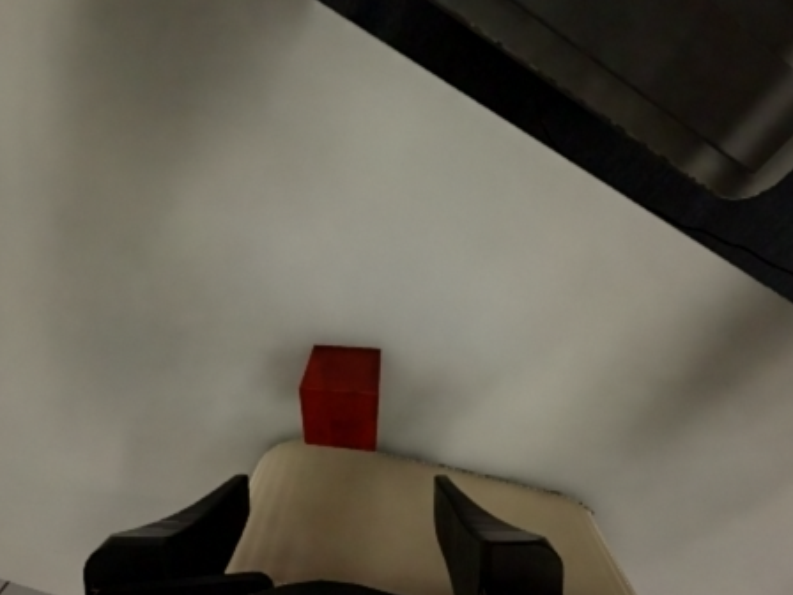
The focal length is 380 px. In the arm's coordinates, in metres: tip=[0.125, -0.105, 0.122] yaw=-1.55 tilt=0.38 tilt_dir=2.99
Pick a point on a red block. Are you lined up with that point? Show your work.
Red block: at (337, 420)
Spot straight below the gripper: (352, 412)
Gap right in the image ~ -0.010 m
Gap up in the image ~ -0.008 m
Image right, in the arm's axes = (cos(yaw), sin(yaw)) = (cos(-1.55), sin(-1.55)) = (0.021, -1.000)
Image up, in the arm's axes = (-sin(yaw), cos(yaw)) = (1.000, 0.021)
Move = gap right * image right + gap up * image up = -0.010 * (0.021, -1.000) + (-0.008) * (1.000, 0.021) = (-0.008, 0.010) m
New position = tip + move = (0.125, -0.105) + (-0.008, 0.010) = (0.117, -0.095) m
Distance to move = sqrt((-0.008)**2 + 0.010**2) = 0.013 m
Lined up (within 0.02 m)? 0.013 < 0.02, so yes
